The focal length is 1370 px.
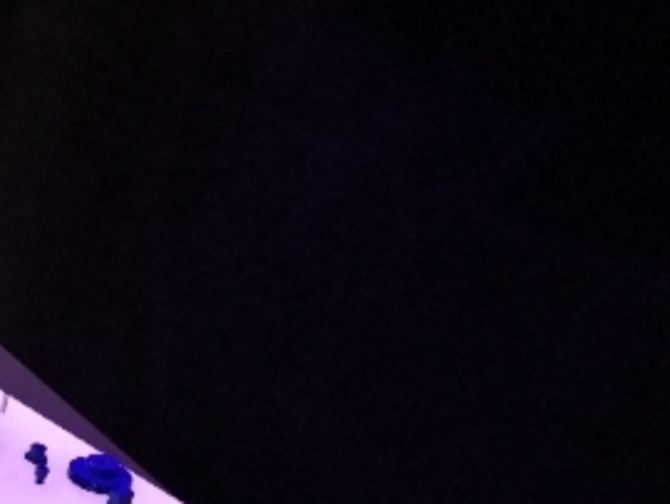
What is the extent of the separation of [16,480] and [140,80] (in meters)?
0.920

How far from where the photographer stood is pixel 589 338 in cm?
142.9

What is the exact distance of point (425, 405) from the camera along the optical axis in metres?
1.570

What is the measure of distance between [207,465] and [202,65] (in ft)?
1.788

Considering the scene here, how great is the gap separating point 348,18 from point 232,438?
0.556 meters

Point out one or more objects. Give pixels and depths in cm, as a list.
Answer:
- large blue gear (115,475): 125.8 cm

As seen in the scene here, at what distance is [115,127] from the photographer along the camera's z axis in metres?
2.021

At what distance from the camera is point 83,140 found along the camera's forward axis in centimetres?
207.4

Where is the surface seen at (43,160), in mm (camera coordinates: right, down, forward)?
(-464, -147, 2154)

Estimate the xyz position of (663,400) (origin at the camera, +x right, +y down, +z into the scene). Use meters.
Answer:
(0.314, 0.144, 1.362)

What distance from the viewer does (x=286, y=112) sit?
1753 mm

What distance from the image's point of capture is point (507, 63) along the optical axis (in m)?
1.514

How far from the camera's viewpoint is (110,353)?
200.3 cm

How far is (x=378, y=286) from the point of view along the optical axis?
1.628 meters
